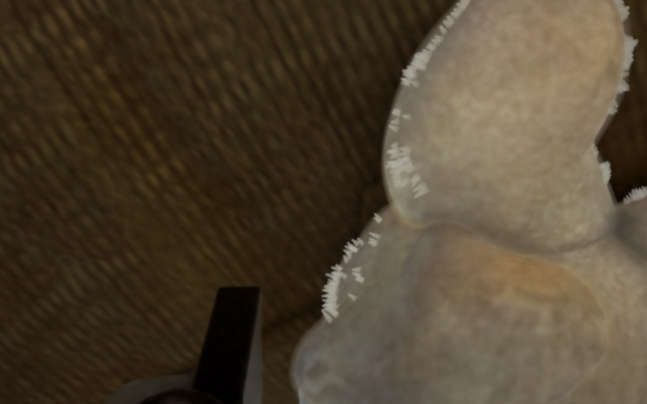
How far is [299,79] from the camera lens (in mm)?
199

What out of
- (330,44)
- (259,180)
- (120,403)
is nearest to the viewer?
(120,403)

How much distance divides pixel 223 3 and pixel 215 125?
0.028 meters

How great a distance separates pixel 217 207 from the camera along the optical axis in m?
0.222

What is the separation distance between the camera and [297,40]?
0.195 metres

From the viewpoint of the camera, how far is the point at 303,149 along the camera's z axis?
21.0cm

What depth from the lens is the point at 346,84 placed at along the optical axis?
0.651 feet

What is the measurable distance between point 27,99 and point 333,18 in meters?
0.072

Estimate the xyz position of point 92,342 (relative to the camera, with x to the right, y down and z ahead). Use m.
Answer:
(-0.062, 0.038, 0.242)

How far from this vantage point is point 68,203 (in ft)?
0.710

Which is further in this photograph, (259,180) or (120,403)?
(259,180)

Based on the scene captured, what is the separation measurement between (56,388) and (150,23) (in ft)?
0.369

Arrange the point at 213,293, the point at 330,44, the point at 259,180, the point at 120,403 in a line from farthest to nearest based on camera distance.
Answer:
1. the point at 213,293
2. the point at 259,180
3. the point at 330,44
4. the point at 120,403

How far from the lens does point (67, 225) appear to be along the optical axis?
22.0cm

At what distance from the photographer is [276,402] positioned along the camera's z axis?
0.928 feet

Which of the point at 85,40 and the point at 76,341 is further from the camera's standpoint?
the point at 76,341

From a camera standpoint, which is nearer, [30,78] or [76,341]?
[30,78]

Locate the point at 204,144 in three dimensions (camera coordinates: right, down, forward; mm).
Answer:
(-28, -13, 209)

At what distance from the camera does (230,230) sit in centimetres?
22.7

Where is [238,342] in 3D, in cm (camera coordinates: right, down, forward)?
(-1.2, 2.1, 13.2)

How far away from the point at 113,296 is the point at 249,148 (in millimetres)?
58

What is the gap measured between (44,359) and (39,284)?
0.087 ft

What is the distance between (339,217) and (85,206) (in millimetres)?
62
